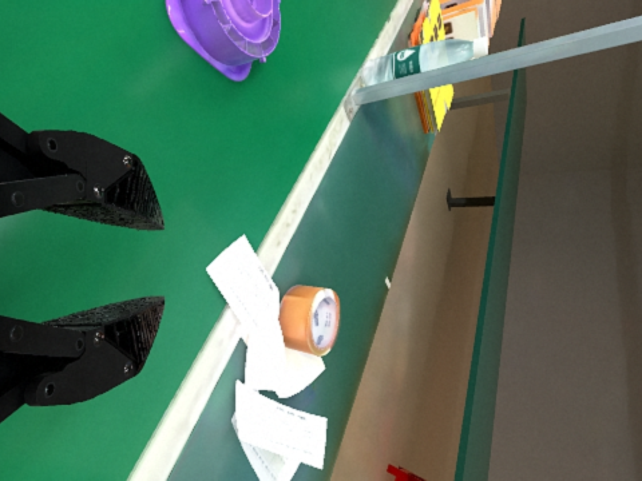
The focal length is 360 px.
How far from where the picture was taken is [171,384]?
1.259 feet

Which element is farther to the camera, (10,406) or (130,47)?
(130,47)

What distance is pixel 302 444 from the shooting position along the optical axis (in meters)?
0.433

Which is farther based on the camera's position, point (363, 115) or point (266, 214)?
point (363, 115)

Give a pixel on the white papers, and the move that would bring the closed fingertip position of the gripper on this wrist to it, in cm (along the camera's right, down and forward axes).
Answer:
(260,428), offset (1.4, 22.3, 24.9)

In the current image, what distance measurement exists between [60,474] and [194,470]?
157mm

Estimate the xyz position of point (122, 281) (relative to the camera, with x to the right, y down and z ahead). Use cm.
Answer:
(-19.4, 4.0, 33.1)

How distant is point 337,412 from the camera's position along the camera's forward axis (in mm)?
714

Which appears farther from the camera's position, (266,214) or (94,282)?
(266,214)

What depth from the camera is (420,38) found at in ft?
3.136

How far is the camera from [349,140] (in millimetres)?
723

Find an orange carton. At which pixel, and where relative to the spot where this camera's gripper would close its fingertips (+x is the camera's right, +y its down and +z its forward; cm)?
(482,12), offset (57.3, -70.0, 92.4)

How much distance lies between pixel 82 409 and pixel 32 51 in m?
0.305

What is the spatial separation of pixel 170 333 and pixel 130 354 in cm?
26.4

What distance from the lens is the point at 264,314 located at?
1.621 feet

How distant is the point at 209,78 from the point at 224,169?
4.25 inches

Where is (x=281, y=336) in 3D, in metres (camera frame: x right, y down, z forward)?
(-0.059, 0.141, 0.520)

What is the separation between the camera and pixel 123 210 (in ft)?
0.446

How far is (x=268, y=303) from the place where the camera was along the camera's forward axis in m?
0.501

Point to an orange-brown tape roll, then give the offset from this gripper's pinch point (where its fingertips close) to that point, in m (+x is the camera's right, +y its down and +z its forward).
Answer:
[302,324], offset (0.064, 0.107, 0.318)
